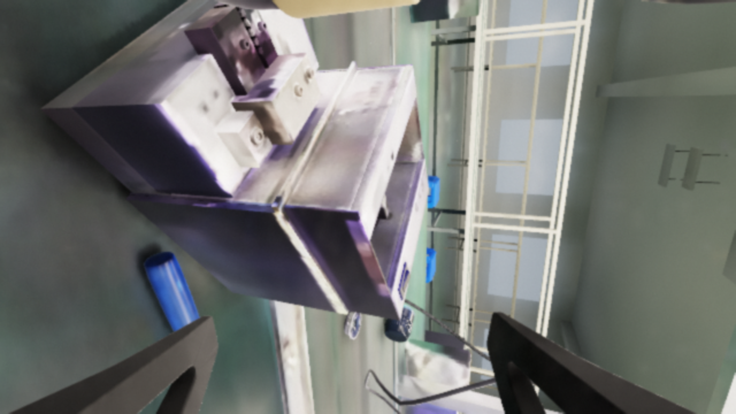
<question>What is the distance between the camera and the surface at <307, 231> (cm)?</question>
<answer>Approx. 17.1 centimetres</answer>
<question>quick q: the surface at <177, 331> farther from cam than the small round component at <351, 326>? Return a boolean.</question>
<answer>False</answer>
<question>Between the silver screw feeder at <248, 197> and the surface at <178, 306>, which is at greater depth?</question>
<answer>The surface at <178, 306></answer>
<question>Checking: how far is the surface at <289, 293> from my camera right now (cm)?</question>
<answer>Approx. 24.3 centimetres</answer>
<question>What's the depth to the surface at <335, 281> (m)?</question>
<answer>Approx. 0.211 metres</answer>
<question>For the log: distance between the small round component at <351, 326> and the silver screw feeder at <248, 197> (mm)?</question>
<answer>Approx. 401 millimetres</answer>
